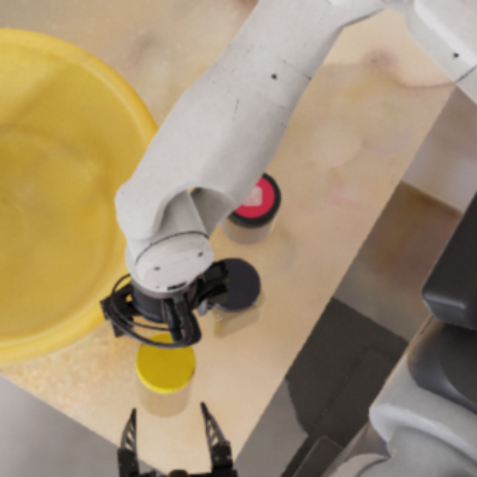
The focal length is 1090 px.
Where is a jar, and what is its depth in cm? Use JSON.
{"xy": [165, 402], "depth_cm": 136.0}
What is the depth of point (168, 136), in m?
1.013
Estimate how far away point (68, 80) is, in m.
1.483
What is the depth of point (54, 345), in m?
1.336
